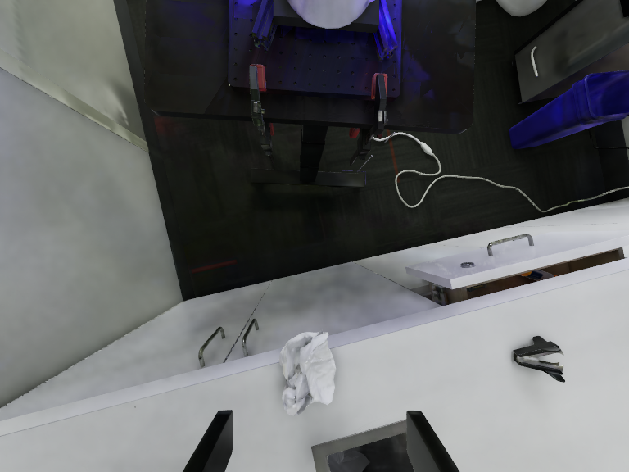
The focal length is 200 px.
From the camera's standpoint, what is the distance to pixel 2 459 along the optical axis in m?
0.263

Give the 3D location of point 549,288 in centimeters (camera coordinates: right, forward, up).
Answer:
(38.5, 33.2, -8.5)

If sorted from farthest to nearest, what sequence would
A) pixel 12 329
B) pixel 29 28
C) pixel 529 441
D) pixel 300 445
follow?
pixel 29 28 → pixel 12 329 → pixel 529 441 → pixel 300 445

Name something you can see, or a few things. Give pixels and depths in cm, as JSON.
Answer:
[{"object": "blue recycling bin", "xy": [549, 120], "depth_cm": 102.2}, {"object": "white crumpled paper", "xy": [318, 383], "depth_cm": 25.9}, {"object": "black staple remover", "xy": [534, 351], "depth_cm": 30.2}]

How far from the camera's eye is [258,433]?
0.948 ft

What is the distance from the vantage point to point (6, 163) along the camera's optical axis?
465 mm

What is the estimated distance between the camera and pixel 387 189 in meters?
1.194

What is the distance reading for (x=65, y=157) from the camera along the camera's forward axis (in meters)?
0.597

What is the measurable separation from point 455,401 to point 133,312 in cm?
94.2

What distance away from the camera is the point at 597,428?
332mm

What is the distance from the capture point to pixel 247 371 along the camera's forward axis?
28.8cm

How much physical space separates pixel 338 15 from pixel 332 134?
0.891 metres

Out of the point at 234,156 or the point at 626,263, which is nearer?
the point at 626,263

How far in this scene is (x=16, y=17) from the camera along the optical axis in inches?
21.66

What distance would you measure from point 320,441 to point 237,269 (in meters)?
0.947

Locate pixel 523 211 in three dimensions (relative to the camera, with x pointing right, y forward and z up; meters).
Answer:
(1.300, 1.264, 0.155)

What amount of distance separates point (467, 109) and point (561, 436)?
1.897 feet
